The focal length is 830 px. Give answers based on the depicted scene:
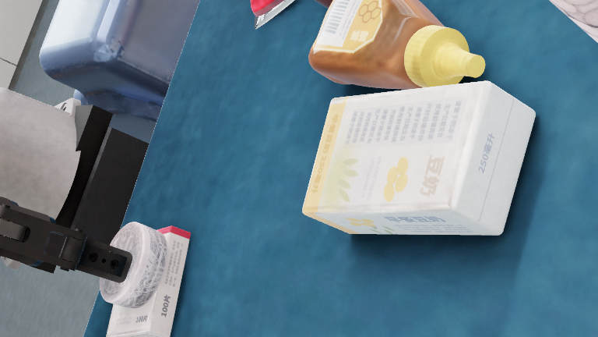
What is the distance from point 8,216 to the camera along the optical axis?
0.505m

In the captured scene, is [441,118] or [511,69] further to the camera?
[511,69]

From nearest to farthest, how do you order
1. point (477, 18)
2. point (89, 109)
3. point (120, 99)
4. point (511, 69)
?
point (511, 69), point (477, 18), point (89, 109), point (120, 99)

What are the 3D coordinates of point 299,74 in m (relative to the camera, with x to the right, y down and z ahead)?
(0.000, -0.068, 0.600)

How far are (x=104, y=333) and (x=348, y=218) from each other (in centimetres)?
32.1

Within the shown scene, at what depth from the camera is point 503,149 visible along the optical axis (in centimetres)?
40.0

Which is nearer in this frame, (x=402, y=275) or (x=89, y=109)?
(x=402, y=275)

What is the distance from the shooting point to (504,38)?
453mm

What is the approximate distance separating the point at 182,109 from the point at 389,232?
0.319 meters

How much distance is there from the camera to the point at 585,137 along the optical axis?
1.275 ft

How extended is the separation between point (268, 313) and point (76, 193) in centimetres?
37.2

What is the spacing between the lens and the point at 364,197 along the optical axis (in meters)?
0.431

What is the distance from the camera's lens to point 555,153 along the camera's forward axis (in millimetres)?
398

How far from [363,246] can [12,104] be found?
484 millimetres

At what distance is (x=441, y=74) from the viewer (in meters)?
0.445

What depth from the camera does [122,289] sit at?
0.602m

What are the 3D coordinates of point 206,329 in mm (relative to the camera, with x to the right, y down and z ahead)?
(-64, 111, 574)
